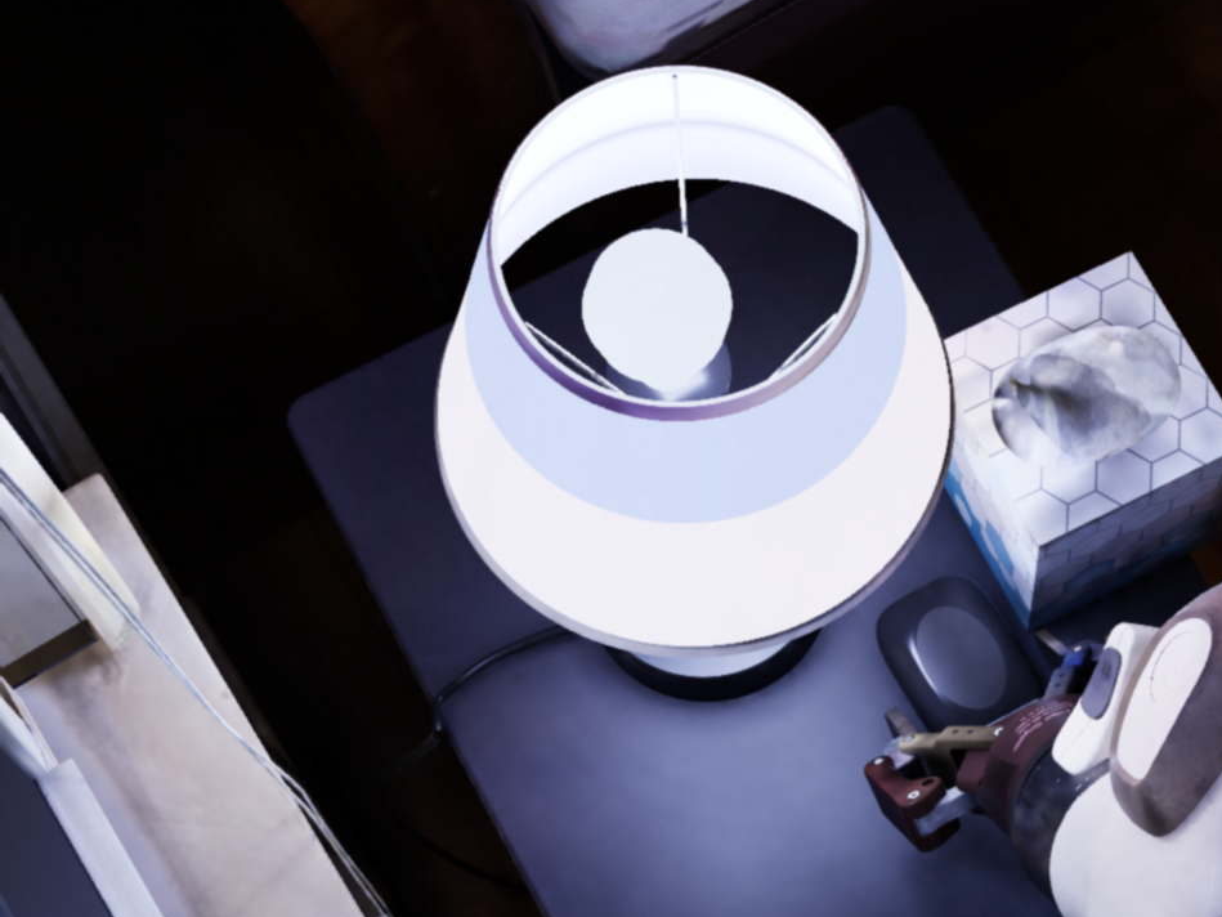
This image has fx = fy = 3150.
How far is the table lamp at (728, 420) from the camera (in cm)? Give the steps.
True size ≈ 22.6 cm
Opposite edges: (497, 188), (886, 578)
Size in pixels = √((886 − 497)² + (578 − 188)²) = 551 px
Distance from the camera = focal length × true size / size in pixels = 3150 × 22.6 / 551 = 129.2 cm
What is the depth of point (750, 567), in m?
1.26
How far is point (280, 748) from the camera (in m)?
2.23
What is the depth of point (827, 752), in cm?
154.1
